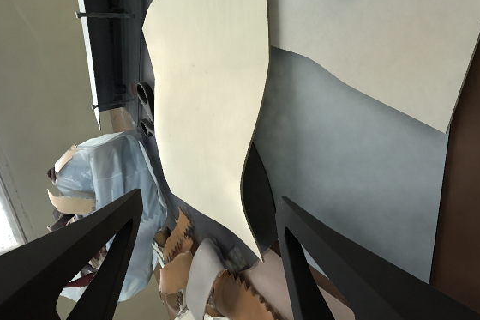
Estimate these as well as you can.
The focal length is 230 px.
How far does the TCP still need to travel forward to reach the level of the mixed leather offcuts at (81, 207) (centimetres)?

about 14.1 centimetres

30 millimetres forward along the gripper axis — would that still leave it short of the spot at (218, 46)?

yes

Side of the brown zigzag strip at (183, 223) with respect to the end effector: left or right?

left

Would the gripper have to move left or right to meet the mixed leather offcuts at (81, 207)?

left

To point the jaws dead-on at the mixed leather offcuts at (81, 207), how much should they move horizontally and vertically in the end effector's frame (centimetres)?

left: 17.9 centimetres, then down: 14.1 centimetres

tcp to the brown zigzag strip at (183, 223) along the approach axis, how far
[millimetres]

about 111 millimetres

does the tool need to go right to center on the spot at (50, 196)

no

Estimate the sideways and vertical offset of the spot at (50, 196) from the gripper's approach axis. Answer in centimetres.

left: 23.2 centimetres, then down: 13.7 centimetres

